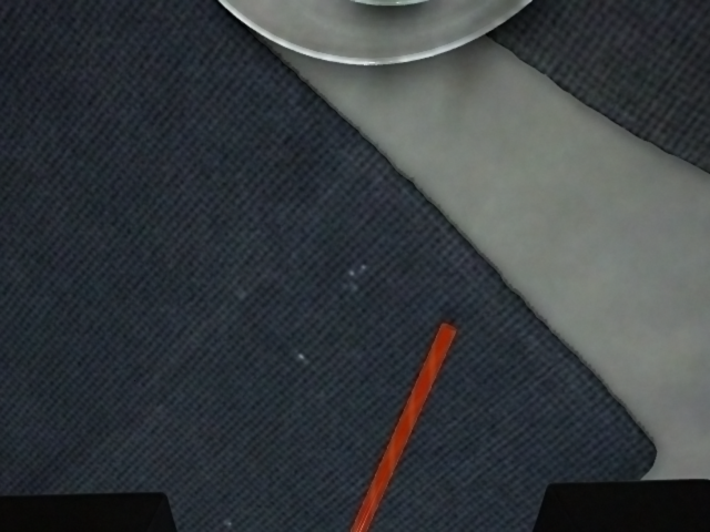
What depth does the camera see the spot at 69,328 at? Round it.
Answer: 29 cm
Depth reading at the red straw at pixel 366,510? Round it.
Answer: 28 cm
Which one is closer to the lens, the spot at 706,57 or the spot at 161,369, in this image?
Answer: The spot at 706,57
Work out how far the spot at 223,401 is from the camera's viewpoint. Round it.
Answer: 29 cm
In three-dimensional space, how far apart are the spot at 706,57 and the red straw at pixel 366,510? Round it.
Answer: 28 cm
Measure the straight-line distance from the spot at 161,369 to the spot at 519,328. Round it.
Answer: 20 cm
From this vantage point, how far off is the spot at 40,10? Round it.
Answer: 25 cm
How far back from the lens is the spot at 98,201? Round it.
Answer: 27 cm
